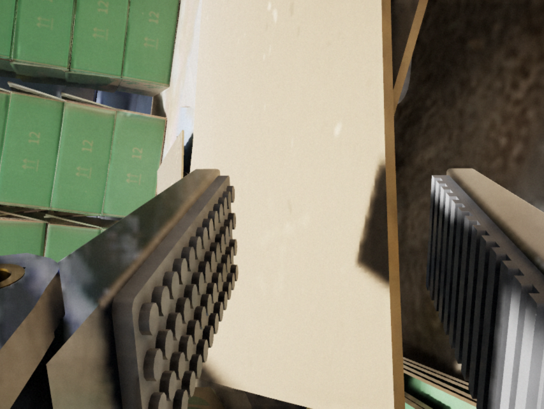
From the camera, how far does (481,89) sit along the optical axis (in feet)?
0.690

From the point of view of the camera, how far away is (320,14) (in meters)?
0.157

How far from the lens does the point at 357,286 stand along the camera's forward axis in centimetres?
12.4

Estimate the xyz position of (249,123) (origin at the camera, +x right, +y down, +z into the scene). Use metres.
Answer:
(-0.008, -0.029, 0.202)

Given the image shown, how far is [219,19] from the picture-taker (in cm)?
26.3

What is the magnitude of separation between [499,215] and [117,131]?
38.84 inches

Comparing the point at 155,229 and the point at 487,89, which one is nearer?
the point at 155,229

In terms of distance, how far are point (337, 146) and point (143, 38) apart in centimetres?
96.2

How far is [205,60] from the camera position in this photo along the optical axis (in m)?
0.287

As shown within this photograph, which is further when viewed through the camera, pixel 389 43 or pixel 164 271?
pixel 389 43

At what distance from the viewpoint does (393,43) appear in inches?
5.85

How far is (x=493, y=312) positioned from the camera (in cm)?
6.3

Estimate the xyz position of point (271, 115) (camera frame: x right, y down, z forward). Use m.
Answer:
(0.000, -0.029, 0.182)

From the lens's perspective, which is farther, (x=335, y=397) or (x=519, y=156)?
(x=519, y=156)

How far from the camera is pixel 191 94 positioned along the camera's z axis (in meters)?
0.342

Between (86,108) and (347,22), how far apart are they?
0.919m

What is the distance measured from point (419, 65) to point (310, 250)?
14.4 centimetres
